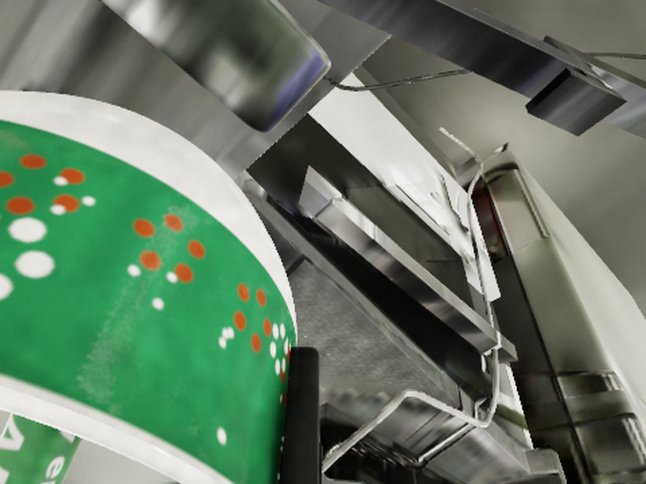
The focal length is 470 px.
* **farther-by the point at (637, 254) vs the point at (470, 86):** 14.5 inches
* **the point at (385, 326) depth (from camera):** 21.6 inches
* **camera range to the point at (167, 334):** 2.7 inches
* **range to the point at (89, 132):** 3.2 inches
